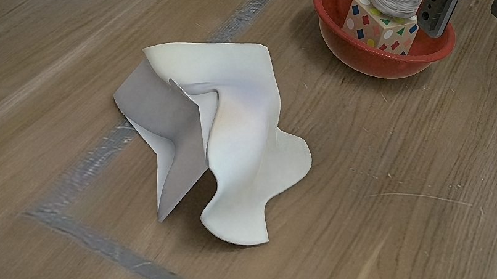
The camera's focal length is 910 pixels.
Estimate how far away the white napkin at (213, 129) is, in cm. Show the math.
Real size ≈ 19.1 cm
Opposite edges: (182, 42), (255, 245)
Apparent size = sqrt((255 - 182)^2 + (245 - 42)^2) = 216 px
Depth = focal length * real size / apparent size = 910 * 19.1 / 216 = 80.5 cm
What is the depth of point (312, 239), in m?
0.777
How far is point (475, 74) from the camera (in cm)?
106.1
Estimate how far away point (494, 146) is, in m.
0.960
